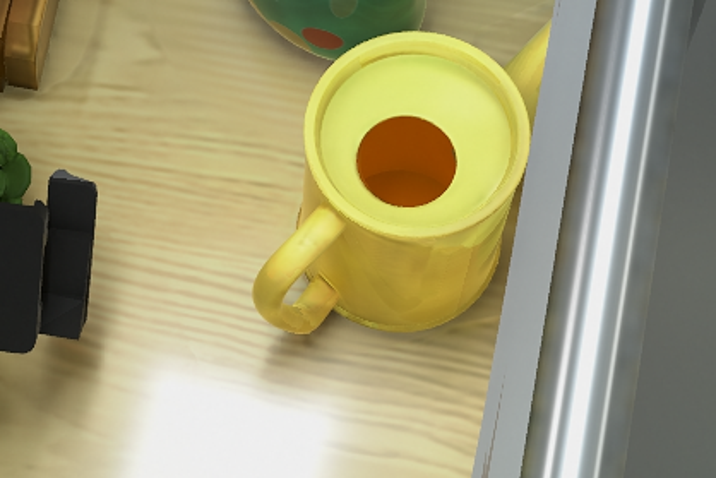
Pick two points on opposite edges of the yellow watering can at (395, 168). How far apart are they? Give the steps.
Actual size: about 9.1 cm
Opposite edges: (303, 142), (511, 202)
Size in pixels = sqrt((511 - 303)^2 + (202 - 142)^2) = 216 px
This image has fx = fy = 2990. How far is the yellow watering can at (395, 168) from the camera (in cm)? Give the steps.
Depth = focal length * actual size / size in pixels = 2990 * 9.1 / 216 = 126.0 cm
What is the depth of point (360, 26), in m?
1.351
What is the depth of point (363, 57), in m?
1.273
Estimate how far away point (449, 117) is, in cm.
127.2
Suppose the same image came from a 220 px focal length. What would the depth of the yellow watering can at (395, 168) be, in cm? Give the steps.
Depth = focal length * actual size / size in pixels = 220 * 9.1 / 216 = 9.3 cm
